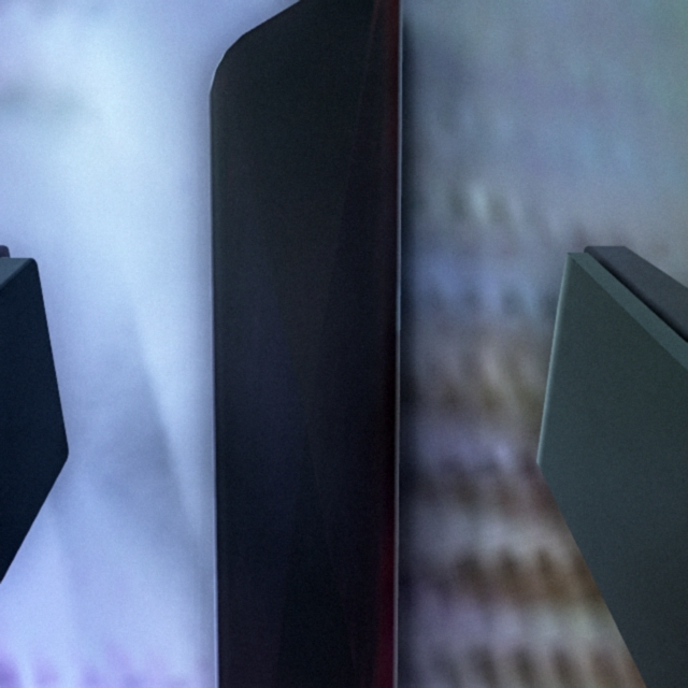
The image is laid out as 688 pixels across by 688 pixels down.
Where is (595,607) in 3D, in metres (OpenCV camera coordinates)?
(0.030, 0.031, 0.088)

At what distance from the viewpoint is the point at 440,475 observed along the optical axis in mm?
89

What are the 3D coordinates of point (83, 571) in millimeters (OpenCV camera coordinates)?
(-30, 27, 86)

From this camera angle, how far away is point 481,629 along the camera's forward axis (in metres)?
0.087

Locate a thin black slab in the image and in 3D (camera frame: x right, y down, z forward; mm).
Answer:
(295, 624), at (-5, 28, 74)

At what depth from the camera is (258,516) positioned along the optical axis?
7.5 cm

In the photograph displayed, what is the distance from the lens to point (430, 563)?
8.8 cm

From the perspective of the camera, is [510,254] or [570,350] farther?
[510,254]

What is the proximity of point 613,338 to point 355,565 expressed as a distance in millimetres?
34

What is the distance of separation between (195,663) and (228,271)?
4.6cm

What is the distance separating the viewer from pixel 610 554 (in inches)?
2.41

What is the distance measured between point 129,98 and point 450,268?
0.045 meters

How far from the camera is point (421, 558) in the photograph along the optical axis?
8.8cm

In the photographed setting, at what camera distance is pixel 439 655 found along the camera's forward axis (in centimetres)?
8.7

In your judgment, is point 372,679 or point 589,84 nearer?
point 372,679

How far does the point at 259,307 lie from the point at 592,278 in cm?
3.3

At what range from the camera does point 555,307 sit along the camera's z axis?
91 millimetres
